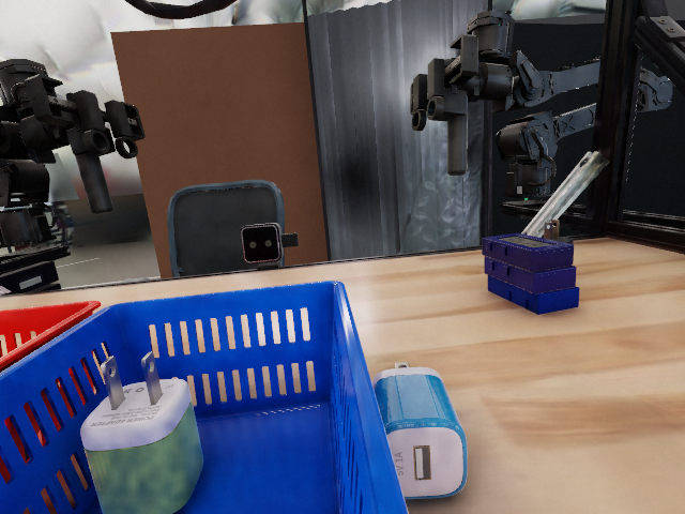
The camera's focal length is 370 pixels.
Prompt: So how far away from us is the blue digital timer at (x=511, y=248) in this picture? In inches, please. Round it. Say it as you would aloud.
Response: Ten inches

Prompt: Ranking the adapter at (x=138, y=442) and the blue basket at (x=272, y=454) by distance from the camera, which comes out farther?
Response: The blue basket

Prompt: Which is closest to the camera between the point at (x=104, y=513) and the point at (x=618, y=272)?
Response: The point at (x=104, y=513)

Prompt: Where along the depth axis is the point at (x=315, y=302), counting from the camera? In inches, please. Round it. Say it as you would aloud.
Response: Seven inches

